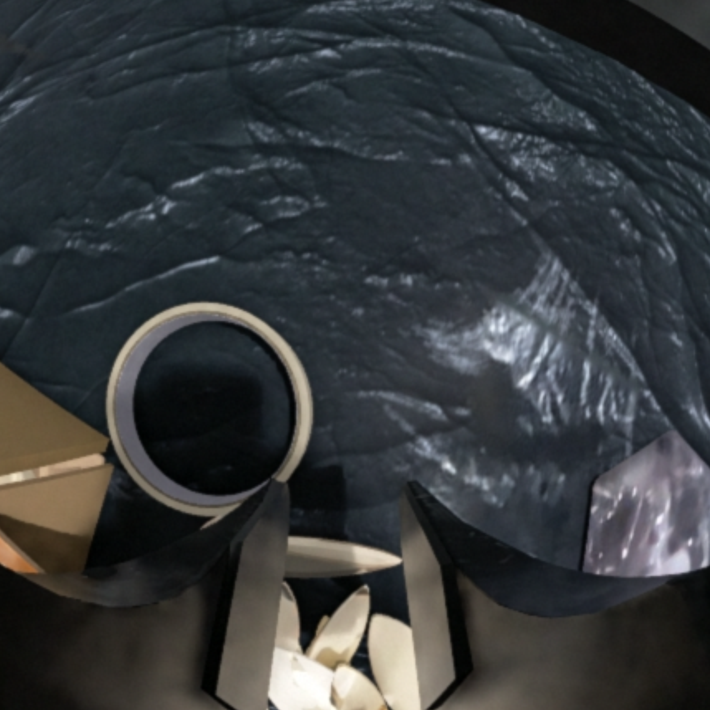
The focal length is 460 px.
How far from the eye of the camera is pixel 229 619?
64mm

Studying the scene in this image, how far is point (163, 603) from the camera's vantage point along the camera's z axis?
47 millimetres

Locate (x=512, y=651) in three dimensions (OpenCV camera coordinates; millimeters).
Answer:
(17, 34, 43)

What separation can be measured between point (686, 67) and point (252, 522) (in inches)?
67.25

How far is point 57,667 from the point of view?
0.082 ft

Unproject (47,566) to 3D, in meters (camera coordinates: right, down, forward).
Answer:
(-0.132, 0.098, 0.158)

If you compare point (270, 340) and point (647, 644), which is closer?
point (647, 644)

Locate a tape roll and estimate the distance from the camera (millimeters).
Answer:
[201,505], 183 millimeters

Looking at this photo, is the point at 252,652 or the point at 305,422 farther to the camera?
the point at 305,422

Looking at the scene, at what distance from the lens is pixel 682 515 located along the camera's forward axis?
0.636 feet

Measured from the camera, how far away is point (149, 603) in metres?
0.044

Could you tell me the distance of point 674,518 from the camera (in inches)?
7.62

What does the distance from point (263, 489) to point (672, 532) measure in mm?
213

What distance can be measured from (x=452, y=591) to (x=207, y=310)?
0.156 metres

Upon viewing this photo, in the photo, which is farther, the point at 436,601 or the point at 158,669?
the point at 436,601

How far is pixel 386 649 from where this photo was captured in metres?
0.189

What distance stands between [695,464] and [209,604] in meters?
0.245

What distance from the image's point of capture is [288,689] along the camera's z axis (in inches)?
7.19
